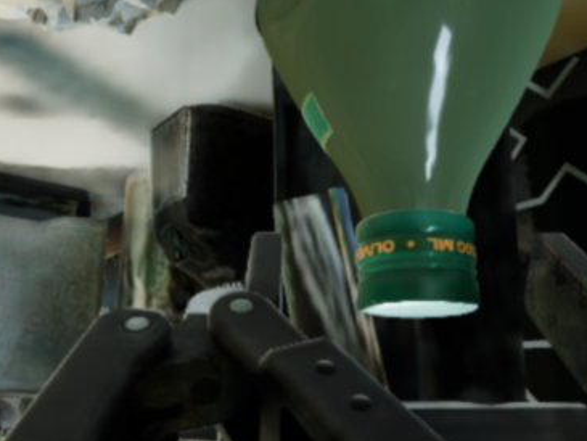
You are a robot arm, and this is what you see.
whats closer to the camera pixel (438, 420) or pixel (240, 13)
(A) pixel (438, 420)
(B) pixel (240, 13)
A
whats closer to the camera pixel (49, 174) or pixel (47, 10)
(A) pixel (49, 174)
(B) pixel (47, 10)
B
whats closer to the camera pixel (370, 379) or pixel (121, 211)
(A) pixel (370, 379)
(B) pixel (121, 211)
A
